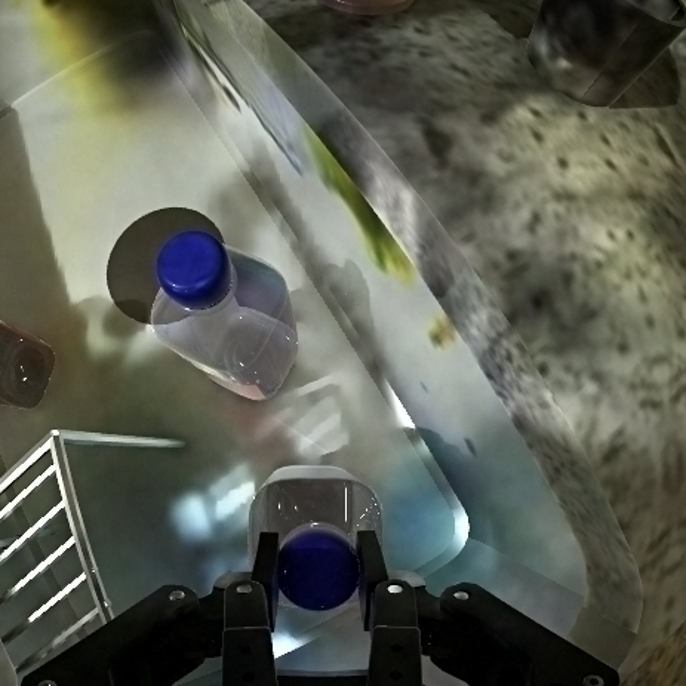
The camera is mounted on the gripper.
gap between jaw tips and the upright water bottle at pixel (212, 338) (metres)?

Roughly 0.104 m

